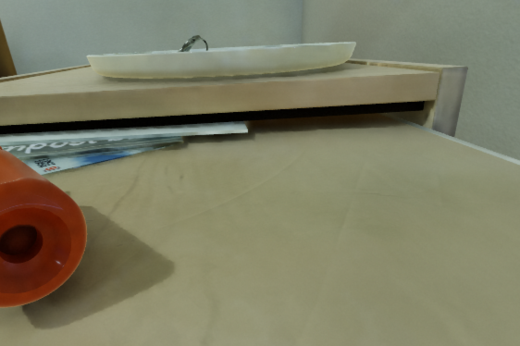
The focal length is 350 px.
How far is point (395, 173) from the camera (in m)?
0.16
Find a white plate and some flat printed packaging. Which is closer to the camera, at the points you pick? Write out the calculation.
White plate: at (150, 66), depth ~ 25.3 cm
Flat printed packaging: at (224, 128), depth ~ 22.7 cm
Depths: 22.7 < 25.3
Closer: flat printed packaging
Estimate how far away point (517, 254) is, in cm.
9.6
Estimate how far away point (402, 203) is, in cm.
13.0
